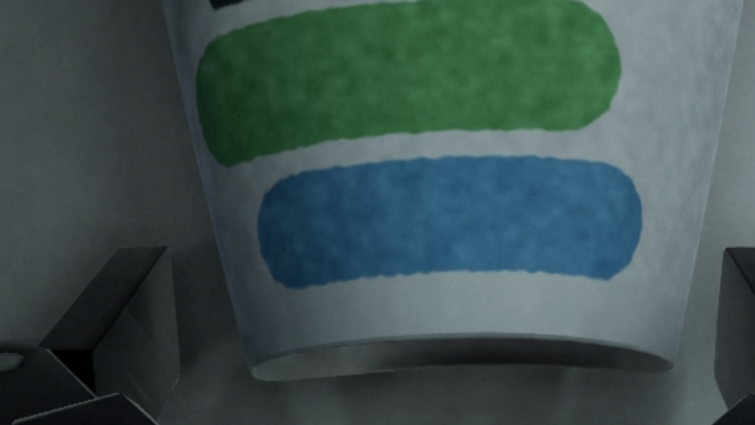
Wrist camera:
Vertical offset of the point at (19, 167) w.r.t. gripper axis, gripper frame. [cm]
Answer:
Up: 1.3 cm
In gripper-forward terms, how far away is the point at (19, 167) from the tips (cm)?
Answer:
2.0 cm
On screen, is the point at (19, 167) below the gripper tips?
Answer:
No
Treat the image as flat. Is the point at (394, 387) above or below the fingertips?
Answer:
Below
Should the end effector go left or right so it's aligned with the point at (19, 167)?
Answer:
Left
